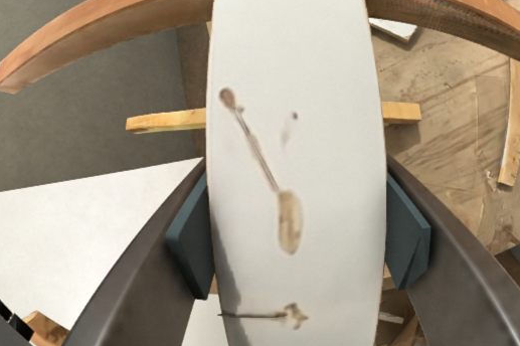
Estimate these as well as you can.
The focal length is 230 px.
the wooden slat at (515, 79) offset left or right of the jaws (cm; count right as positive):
+36
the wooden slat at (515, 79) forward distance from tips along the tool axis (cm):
19
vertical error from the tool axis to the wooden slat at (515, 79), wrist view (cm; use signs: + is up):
+7
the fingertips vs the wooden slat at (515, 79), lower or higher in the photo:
lower
